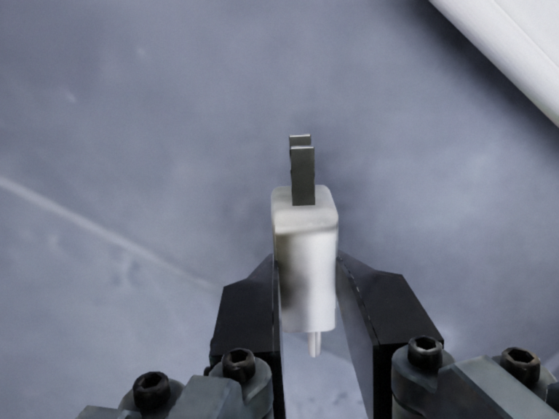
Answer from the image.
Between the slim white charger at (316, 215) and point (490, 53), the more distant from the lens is point (490, 53).
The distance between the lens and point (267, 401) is 0.07 m.
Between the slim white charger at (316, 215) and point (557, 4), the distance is 0.08 m.
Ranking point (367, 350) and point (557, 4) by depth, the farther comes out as point (557, 4).
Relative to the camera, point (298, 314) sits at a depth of 0.13 m.
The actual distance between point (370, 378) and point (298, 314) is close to 0.05 m.
